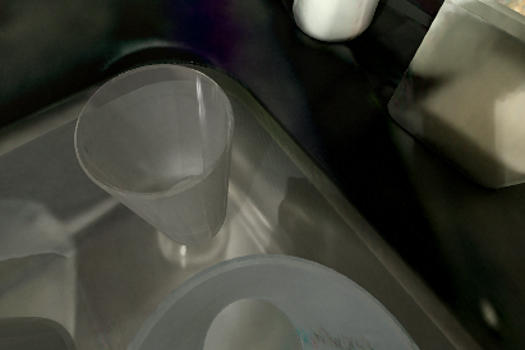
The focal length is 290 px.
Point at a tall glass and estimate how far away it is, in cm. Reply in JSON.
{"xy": [175, 119], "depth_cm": 19.4}
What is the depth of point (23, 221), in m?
0.209
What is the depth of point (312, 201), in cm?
16.8
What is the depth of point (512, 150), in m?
0.113
